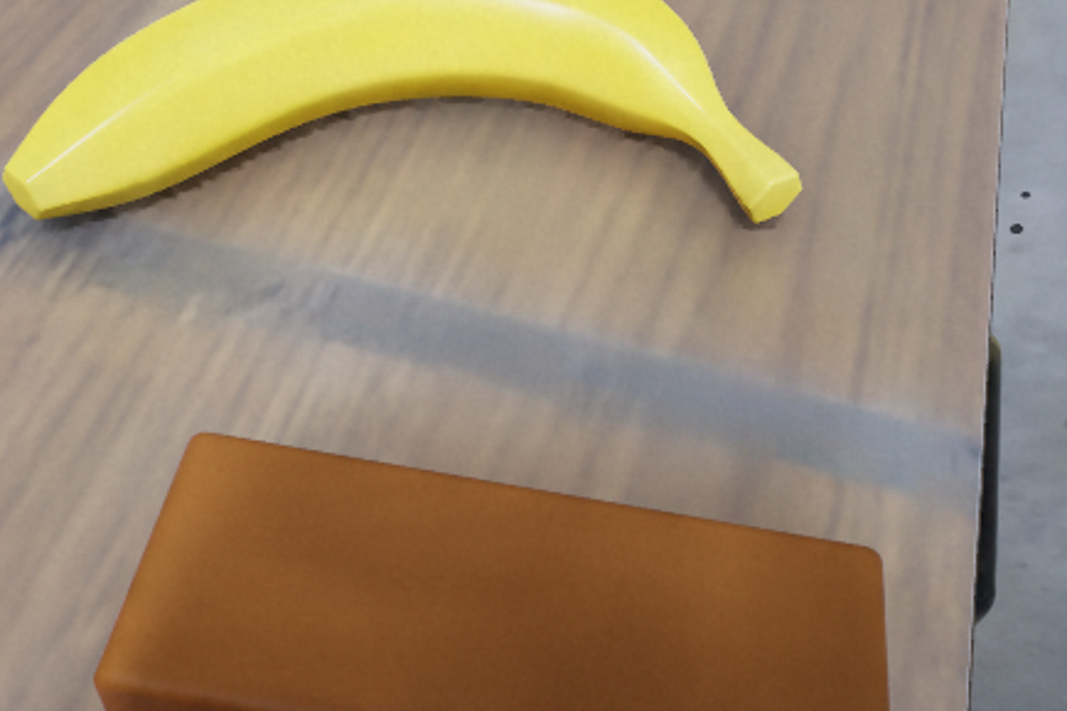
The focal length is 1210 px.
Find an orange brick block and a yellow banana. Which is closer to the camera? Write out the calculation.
Orange brick block: pixel (679, 655), depth ≈ 15.5 cm
Yellow banana: pixel (615, 50), depth ≈ 28.1 cm
Comparison: 15.5 < 28.1
Answer: orange brick block
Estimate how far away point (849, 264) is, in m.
0.28
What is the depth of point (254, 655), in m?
0.15
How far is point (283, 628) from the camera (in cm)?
15.4
